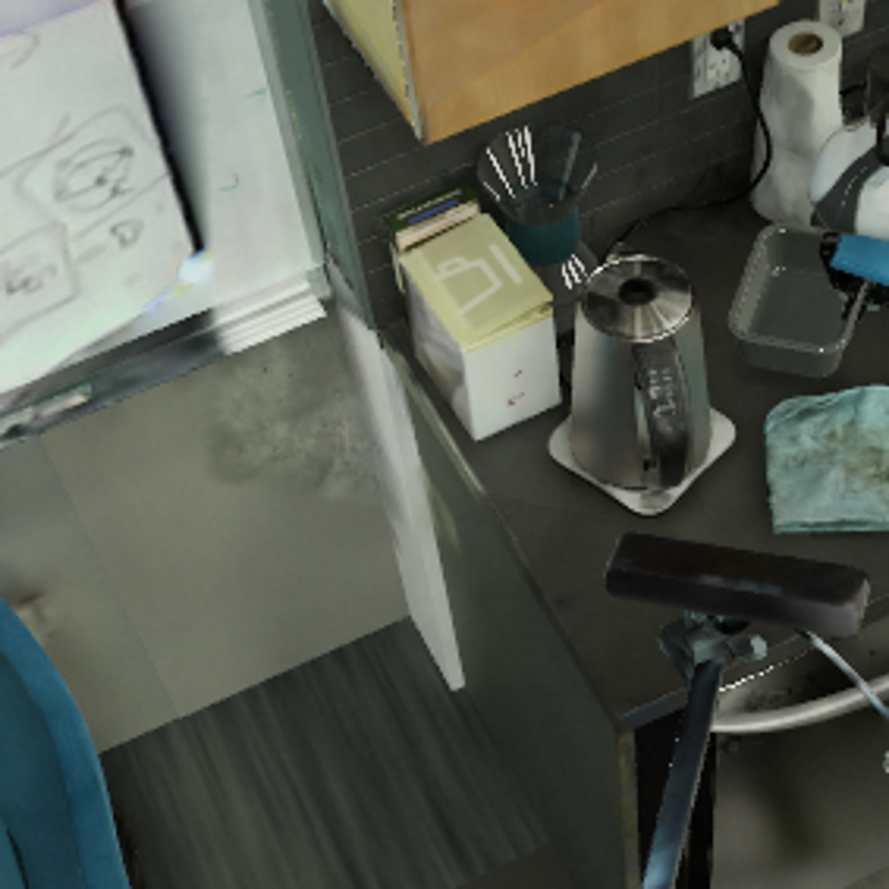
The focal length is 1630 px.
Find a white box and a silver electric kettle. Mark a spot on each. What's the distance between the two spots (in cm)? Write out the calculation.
White box: at (479, 334), depth: about 171.6 cm
Silver electric kettle: at (623, 391), depth: about 163.6 cm
Difference in the image plane: about 15.9 cm
Depth difference = 171.6 - 163.6 = 8.0 cm
Distance = sqrt(difference in the image plane^2 + depth difference^2) = sqrt(15.9^2 + 8.0^2) = 17.8 cm
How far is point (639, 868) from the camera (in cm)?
202.1
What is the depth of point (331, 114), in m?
1.69
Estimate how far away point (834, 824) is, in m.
2.08
